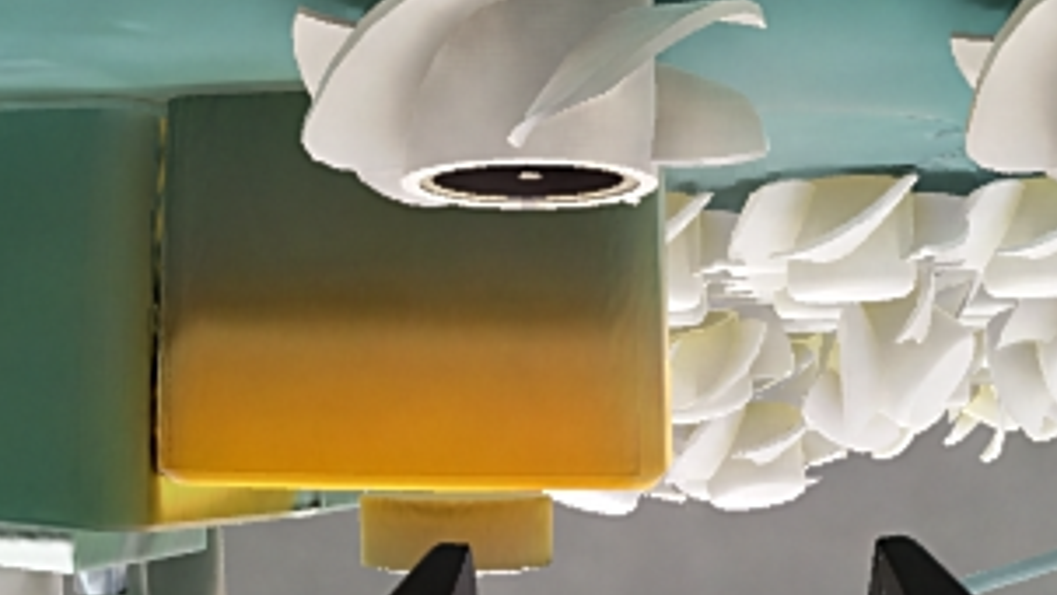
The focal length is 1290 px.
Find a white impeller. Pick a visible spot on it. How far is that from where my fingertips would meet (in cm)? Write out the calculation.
Where the fingertips would meet: pixel (673, 594), depth ≈ 10.6 cm
White impeller: pixel (460, 68), depth ≈ 11.4 cm
Ahead = object depth - fingertip depth = 11.4 - 10.6 = 0.8 cm
Right of the fingertips ≈ -1.9 cm
Down from the fingertips ≈ -4.6 cm
Distance = √(ahead² + right² + down²) = √(0.8² + (-1.9)² + (-4.6)²) = 5.0 cm
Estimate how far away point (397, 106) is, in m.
0.116
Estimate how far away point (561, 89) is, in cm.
10.4
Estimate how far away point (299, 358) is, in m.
0.160
